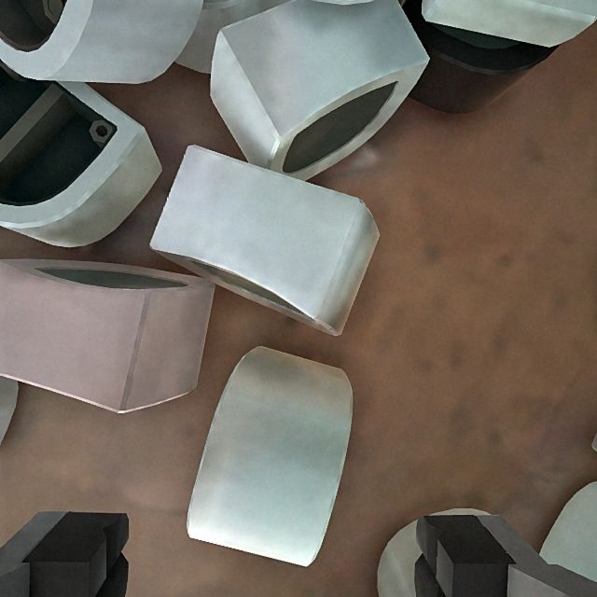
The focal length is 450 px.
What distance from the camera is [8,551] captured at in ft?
0.217

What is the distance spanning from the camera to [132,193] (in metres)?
0.126

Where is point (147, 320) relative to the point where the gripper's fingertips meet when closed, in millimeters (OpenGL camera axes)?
(-26, 42, -8)

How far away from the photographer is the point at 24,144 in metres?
0.109

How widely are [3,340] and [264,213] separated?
66 millimetres

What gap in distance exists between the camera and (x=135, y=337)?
0.299 ft

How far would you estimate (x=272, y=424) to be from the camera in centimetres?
10.0

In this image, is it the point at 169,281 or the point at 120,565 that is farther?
the point at 169,281

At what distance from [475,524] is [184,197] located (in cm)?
8.9

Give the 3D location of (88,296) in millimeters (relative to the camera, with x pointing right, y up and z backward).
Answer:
(-45, 1, -97)

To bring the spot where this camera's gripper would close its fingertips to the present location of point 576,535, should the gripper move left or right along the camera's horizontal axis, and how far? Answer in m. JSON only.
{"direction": "right", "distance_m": 0.087}

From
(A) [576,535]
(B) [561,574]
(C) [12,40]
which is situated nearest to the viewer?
(B) [561,574]

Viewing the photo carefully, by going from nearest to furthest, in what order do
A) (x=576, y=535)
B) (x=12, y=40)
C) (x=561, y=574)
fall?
1. (x=561, y=574)
2. (x=12, y=40)
3. (x=576, y=535)

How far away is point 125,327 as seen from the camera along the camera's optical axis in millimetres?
92

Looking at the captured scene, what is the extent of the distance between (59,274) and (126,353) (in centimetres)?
3.6

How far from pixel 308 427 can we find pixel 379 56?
3.35 inches

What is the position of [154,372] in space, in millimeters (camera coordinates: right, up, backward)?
(-31, -16, -97)

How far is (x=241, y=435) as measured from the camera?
9.9 centimetres

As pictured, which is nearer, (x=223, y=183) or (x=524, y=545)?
(x=524, y=545)

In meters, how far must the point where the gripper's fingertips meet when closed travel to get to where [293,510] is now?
0.014

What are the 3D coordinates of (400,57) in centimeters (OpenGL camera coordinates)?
(2.3, 5.5, -10.4)

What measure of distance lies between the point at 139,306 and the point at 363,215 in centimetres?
4.9

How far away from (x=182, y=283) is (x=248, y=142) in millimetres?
43

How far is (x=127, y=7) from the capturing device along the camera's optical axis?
8.7 cm

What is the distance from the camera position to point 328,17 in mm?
99

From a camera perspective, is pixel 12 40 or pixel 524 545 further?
pixel 12 40

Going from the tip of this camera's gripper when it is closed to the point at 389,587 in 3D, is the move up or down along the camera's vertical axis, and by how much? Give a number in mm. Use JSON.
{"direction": "down", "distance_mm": 37}
